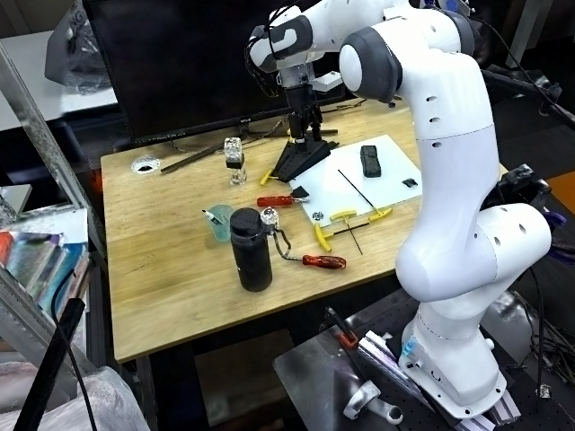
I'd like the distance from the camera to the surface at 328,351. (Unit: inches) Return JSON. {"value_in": 39.6}
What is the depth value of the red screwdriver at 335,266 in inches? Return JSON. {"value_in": 43.7}
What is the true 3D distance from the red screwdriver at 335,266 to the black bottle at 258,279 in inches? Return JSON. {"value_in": 7.9}
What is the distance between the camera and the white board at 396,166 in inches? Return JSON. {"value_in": 54.5}
